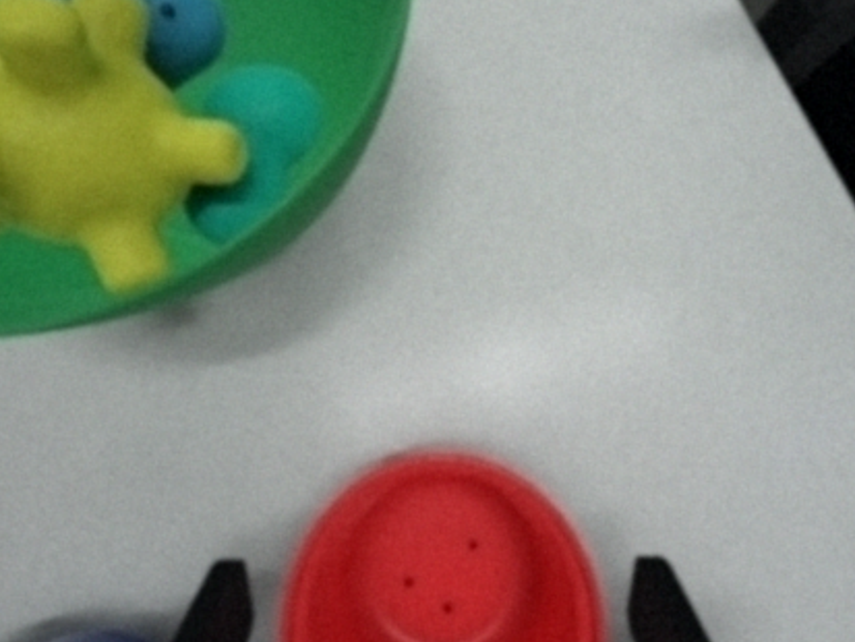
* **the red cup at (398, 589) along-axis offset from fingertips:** 0.9cm.
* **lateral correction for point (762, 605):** 9.3cm to the right.
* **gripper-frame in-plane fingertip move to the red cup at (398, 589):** 1.2cm to the left; 2.9cm down.
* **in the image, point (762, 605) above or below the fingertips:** Below.
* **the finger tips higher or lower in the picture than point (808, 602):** Higher.
